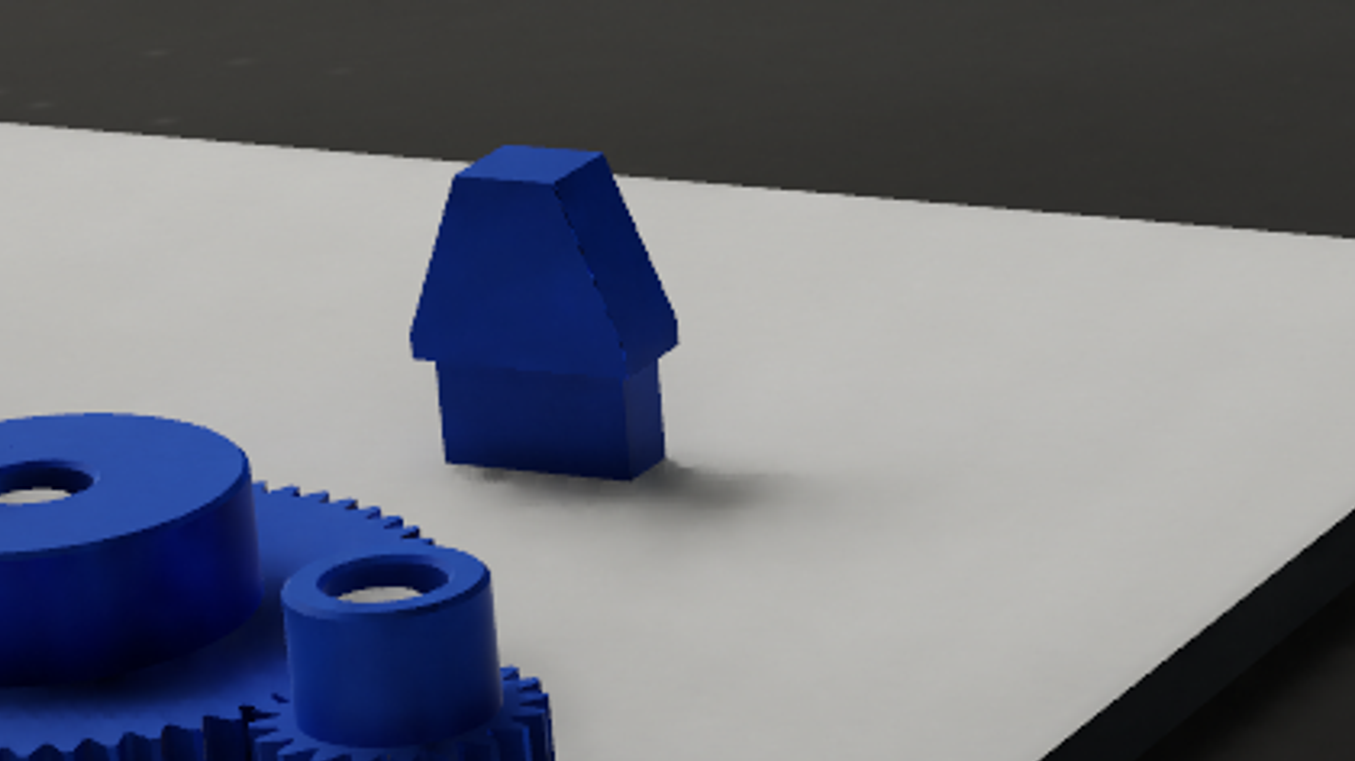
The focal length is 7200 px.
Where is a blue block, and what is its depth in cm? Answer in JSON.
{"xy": [553, 253], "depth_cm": 60.0}
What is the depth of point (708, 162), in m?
0.714
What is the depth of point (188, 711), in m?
0.534
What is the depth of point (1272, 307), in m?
0.638
